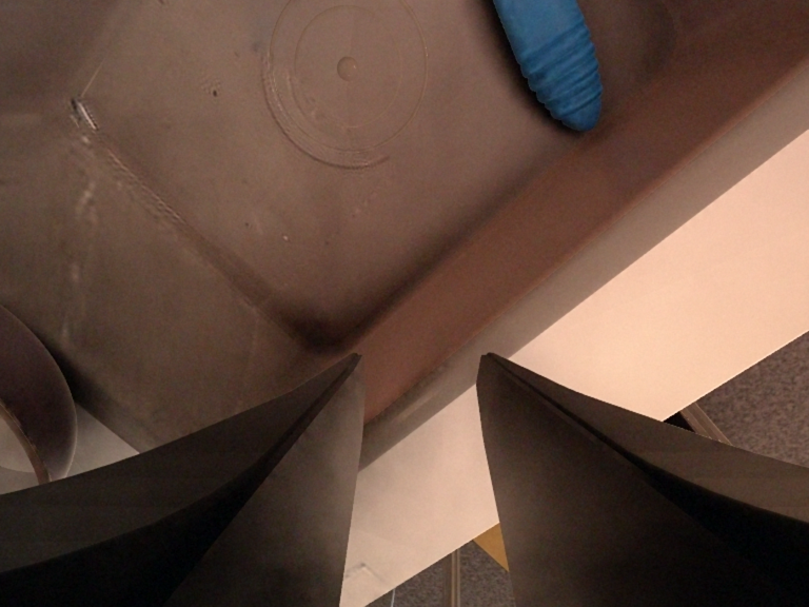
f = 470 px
Is the fork less than 3.2 in from where the fingers end? nope
What lateral correction lines the TCP up with the point at column 654, row 192? right 2.2 in
Which way should the end effector shift to line up with the point at column 283, row 27, left or right? left
Is the point at column 415, row 292 within a radius of 1.8 in around the gripper fingertips? nope
